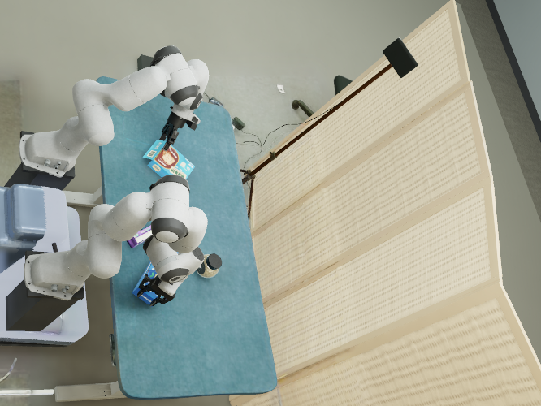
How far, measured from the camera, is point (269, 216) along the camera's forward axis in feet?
13.441

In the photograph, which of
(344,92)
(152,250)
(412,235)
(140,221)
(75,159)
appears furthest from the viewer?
(344,92)

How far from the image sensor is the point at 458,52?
10.453 feet

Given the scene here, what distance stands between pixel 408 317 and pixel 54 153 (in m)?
1.528

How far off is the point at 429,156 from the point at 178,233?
1478mm

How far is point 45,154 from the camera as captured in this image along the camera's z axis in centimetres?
265.2

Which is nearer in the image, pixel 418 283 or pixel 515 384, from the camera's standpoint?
pixel 515 384

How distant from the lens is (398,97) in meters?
3.448

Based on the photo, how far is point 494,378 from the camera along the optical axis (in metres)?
2.583

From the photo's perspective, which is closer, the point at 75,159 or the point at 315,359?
the point at 75,159

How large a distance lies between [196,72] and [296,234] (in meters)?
1.450

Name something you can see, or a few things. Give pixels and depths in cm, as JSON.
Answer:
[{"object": "slim dark stand", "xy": [396, 49], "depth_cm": 330.0}]

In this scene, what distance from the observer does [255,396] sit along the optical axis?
355.2cm

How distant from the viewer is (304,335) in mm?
3405

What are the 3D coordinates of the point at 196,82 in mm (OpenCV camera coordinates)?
(-268, -440, 2576)

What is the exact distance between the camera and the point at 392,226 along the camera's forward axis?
3.202 metres

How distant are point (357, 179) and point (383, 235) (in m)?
0.391

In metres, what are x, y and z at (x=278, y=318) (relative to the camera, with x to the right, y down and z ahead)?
(0.040, 0.603, 3.668)
